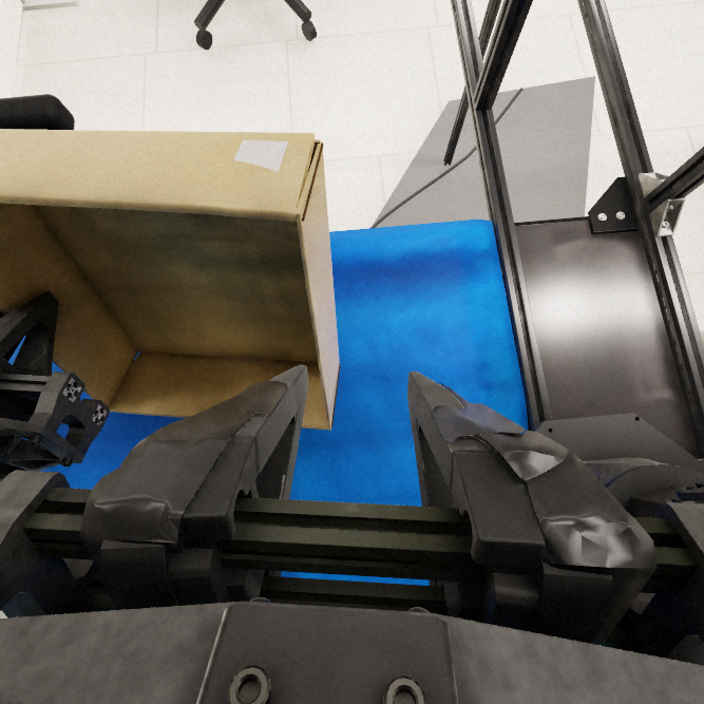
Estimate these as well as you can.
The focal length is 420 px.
Operator: The spot at pixel (x=201, y=73) — depth, in cm? A rough figure will do.
Robot: around 143 cm
Operator: How far back from the lens is the spot at pixel (x=500, y=378), in cm? A rough figure will do.
Robot: around 44 cm
Operator: For this photo, is the spot at pixel (x=37, y=219) or the spot at pixel (x=496, y=215) closer to the camera?
Robot: the spot at pixel (x=37, y=219)
Operator: How far into the scene is the spot at pixel (x=101, y=126), counting from the camera, in cm? A rough figure will do.
Robot: around 140 cm
Operator: Camera distance of the spot at pixel (x=128, y=350), in cm? A rough figure will do.
Robot: around 40 cm
Operator: Estimate depth: the spot at pixel (x=646, y=48). [cm] A rough figure will do.
Robot: around 140 cm
